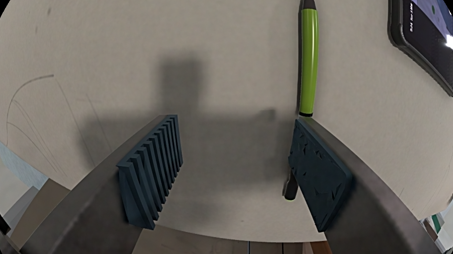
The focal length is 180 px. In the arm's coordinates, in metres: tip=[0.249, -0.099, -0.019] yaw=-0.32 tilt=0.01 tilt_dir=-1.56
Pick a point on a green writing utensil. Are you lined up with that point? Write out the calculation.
Green writing utensil: at (308, 15)
Spot straight below the gripper: (234, 116)
Error right in the image: about 0.040 m
Error up in the image: about 0.063 m
Image right, in the arm's axes = (cos(yaw), sin(yaw)) = (cos(-0.32), sin(-0.32)) = (0.949, -0.315)
Image up, in the arm's axes = (-sin(yaw), cos(yaw)) = (0.315, 0.949)
Move = error right * image right + error up * image up = 0.040 * (0.949, -0.315) + 0.063 * (0.315, 0.949) = (0.058, 0.047) m
New position = tip + move = (0.249, -0.099) + (0.058, 0.047) = (0.307, -0.052) m
Distance to move = sqrt(0.058^2 + 0.047^2) = 0.075 m
Lined up (within 0.02 m)? 0.075 >= 0.02, so no
